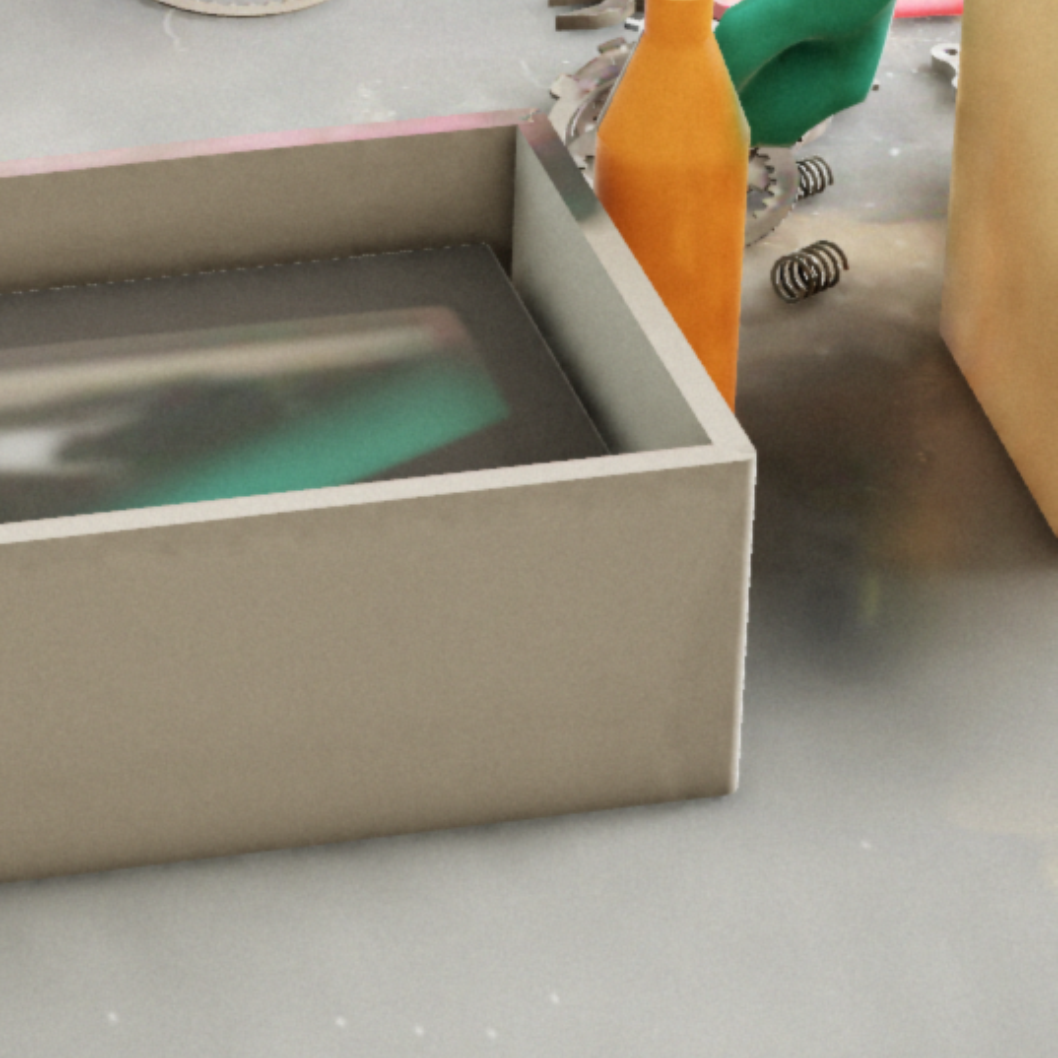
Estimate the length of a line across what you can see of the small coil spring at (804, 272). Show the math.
Physical size ~ 3.5 cm
Opposite edges: (772, 286), (845, 255)
Apparent size = sqrt((845 - 772)**2 + (286 - 255)**2) = 79 px
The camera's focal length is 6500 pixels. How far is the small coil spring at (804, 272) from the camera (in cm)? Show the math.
Depth = focal length * physical size / apparent size = 6500 * 3.5 / 79 = 288.0 cm
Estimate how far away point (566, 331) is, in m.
2.629
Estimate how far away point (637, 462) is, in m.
2.428
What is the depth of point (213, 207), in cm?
265.9
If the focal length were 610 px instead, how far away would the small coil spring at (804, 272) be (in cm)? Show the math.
Depth = focal length * physical size / apparent size = 610 * 3.5 / 79 = 27.0 cm
